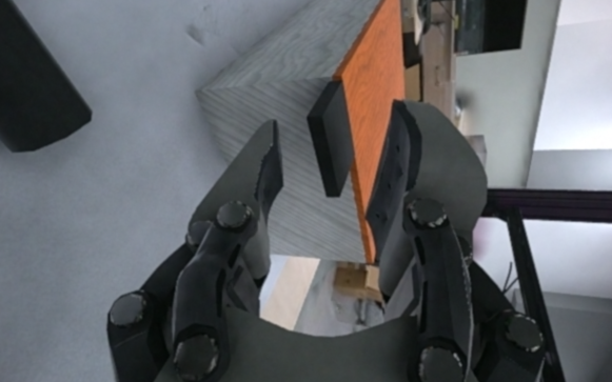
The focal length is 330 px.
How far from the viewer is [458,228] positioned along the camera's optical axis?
89mm

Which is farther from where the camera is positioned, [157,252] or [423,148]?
[157,252]

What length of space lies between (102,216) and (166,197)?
3.0 centimetres

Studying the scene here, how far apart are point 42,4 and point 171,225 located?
0.283ft

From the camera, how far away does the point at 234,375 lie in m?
0.063

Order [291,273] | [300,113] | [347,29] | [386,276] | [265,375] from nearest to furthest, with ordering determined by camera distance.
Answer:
[265,375]
[386,276]
[300,113]
[347,29]
[291,273]

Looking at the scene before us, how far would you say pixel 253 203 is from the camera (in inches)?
3.77

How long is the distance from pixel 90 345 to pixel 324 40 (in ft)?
0.551

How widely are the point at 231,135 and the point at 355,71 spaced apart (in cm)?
6.8

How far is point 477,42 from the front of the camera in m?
1.664

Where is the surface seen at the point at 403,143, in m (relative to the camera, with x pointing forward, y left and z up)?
(0.089, -0.026, 0.013)

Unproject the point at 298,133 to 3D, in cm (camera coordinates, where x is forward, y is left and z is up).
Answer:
(15.6, 0.3, 2.7)

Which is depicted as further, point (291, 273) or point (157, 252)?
point (291, 273)

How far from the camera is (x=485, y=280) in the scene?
0.085m

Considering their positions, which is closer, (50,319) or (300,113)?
(50,319)

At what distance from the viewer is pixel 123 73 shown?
12.6 centimetres

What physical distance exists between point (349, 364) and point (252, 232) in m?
0.039

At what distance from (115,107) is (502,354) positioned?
139mm

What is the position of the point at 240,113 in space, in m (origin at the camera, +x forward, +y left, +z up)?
(0.159, 0.031, 0.037)

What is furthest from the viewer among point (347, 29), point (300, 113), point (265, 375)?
point (347, 29)

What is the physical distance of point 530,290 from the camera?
86.0 cm

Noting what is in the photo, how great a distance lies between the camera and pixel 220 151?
180 millimetres

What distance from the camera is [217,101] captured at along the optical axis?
0.158m
